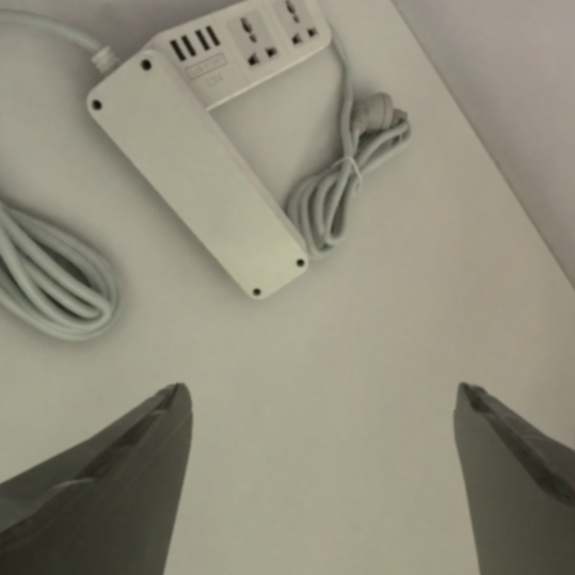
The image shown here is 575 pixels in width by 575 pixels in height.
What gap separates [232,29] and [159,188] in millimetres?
124

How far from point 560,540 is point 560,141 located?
25.80 inches

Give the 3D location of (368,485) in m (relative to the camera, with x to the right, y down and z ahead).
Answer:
(0.069, 0.168, 0.457)

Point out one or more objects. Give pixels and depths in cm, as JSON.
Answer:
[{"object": "white power strip", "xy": [174, 123], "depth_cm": 32.6}]

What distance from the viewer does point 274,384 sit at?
1.337 ft

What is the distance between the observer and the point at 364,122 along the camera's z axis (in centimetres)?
46.7

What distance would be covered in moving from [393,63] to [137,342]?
37.4 cm

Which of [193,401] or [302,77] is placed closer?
[193,401]

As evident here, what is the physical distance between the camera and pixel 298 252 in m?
0.364

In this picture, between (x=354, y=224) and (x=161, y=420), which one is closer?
(x=161, y=420)

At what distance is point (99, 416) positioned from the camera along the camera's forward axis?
0.326 metres

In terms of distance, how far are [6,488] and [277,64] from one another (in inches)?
14.65

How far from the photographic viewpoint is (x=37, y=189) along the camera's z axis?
321mm

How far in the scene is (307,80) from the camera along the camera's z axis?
465mm

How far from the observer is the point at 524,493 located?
0.087m

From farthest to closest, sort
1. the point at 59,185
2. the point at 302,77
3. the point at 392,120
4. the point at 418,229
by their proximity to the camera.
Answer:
the point at 418,229 > the point at 392,120 > the point at 302,77 > the point at 59,185

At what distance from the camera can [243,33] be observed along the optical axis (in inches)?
15.20

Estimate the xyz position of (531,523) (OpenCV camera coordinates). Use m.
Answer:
(0.039, 0.038, 0.084)
